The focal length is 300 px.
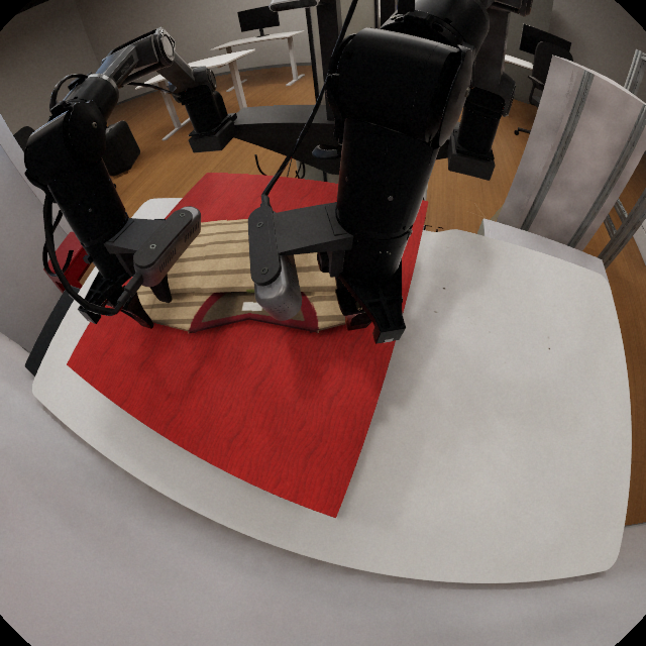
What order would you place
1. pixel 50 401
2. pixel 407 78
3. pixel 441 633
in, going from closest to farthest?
pixel 407 78 < pixel 441 633 < pixel 50 401

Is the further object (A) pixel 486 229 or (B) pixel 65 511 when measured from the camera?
(A) pixel 486 229

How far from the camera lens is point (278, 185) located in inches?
19.16

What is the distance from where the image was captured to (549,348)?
0.403 m

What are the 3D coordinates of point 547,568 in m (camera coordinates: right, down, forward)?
(0.322, 0.352, 0.237)

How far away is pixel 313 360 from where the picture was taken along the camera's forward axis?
32.3 centimetres

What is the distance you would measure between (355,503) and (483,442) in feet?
0.630

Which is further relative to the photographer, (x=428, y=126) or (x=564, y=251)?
(x=564, y=251)

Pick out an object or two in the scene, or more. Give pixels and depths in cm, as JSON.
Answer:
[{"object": "board", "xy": [244, 378], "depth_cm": 31.9}]

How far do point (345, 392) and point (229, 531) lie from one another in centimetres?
27.8

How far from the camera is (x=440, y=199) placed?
5.546ft

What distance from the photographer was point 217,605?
0.470 feet

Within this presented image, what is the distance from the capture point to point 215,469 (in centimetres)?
36.3

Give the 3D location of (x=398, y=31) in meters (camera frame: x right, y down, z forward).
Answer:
(0.039, -0.151, 0.099)

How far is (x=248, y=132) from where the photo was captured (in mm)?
648

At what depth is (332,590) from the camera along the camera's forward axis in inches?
9.04

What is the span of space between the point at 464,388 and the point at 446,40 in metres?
0.405

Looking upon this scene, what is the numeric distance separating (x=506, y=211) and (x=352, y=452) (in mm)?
1298
